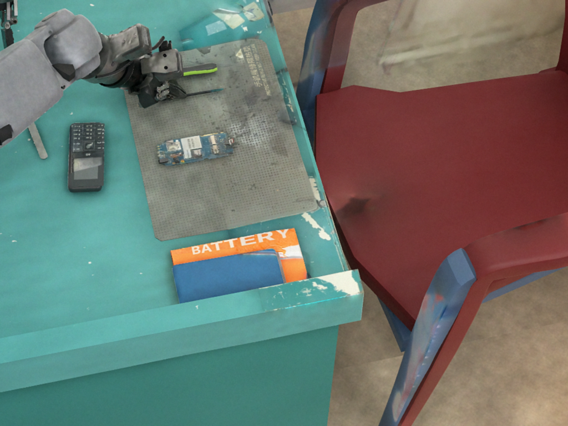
Seen from the camera, the silver tweezers at x=36, y=137 lies at a depth of 232 centimetres.
Point x=517, y=258 lies at a distance from the silver tweezers at x=36, y=137 of about 79 centimetres.
The z-distance from the camera to the black keypad phone at x=87, y=148 is 230 centimetres.
Looking through the camera, the blue circuit board at x=192, y=148 is about 232 centimetres away.
Checking point x=552, y=118 against point x=517, y=258, the one with less depth is point x=517, y=258.
As the crow flies, the blue circuit board at x=192, y=148 to the black keypad phone at x=87, y=148 is 17 centimetres.
